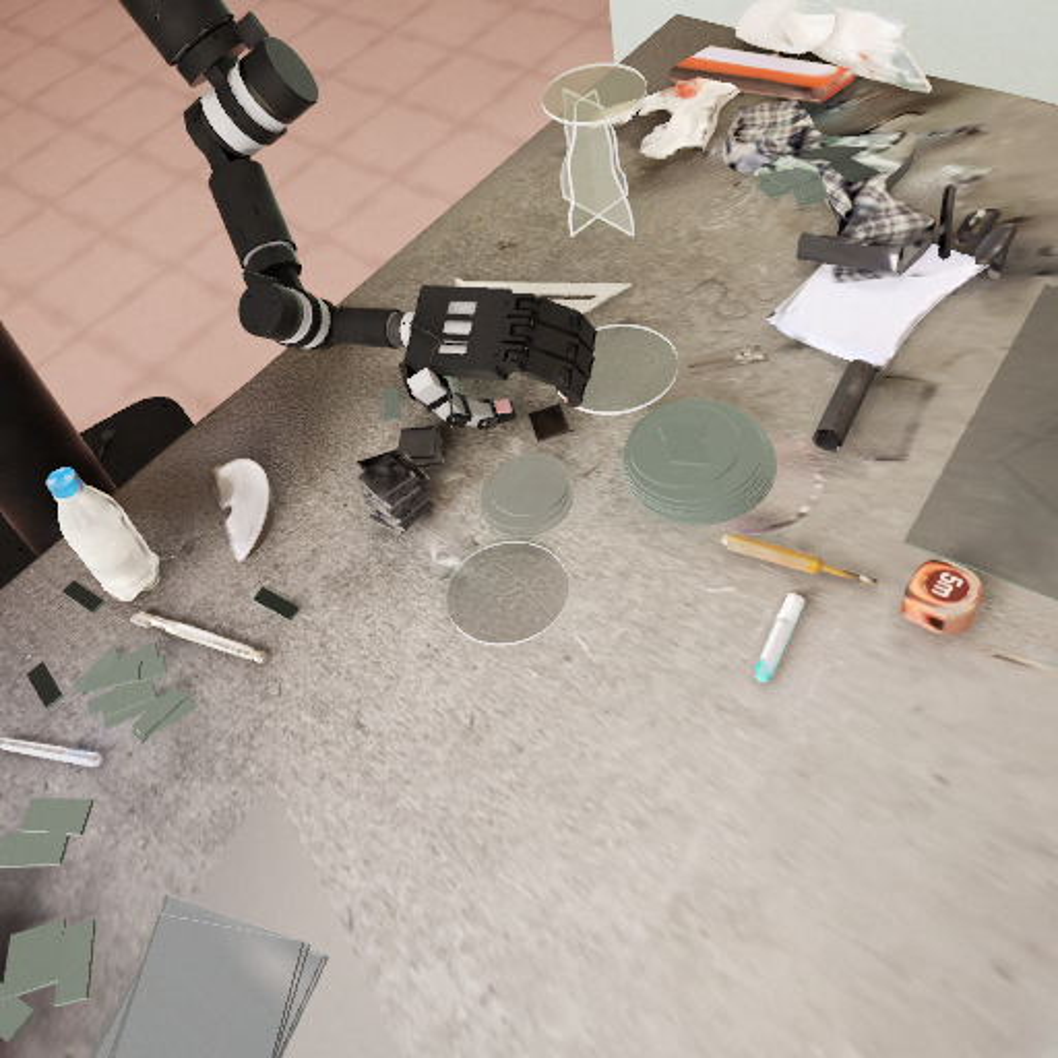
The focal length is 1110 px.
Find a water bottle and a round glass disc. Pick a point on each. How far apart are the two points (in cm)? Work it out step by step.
Water bottle: at (96, 523), depth: about 128.7 cm
Round glass disc: at (490, 600), depth: about 131.0 cm
Gap across the image: about 46.4 cm
Depth gap = 131.0 - 128.7 = 2.3 cm
Distance = sqrt(gap across the image^2 + depth gap^2) = sqrt(46.4^2 + 2.3^2) = 46.5 cm
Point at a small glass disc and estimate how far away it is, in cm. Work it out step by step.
Location: (542, 488)
Edges: (490, 485), (568, 485)
Apparent span = 568 - 490 = 78 px
Real span: about 9.9 cm
Depth = focal length * real span / apparent span = 1110 * 9.9 / 78 = 140.9 cm
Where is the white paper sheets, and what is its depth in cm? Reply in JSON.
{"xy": [856, 306], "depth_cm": 151.3}
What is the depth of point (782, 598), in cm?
125.4
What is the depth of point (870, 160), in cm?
165.5
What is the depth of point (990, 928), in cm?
100.5
